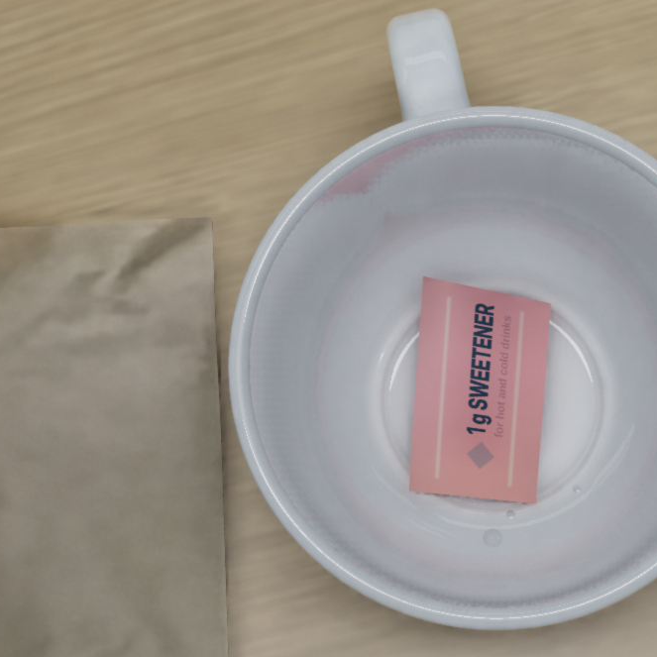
true length of the pink packet seen at column 494, row 330 (centimeters)	6
estimated width of the pink packet seen at column 494, row 330 (centimeters)	3
the brown napkin seen at column 34, row 595 depth (centimeters)	50
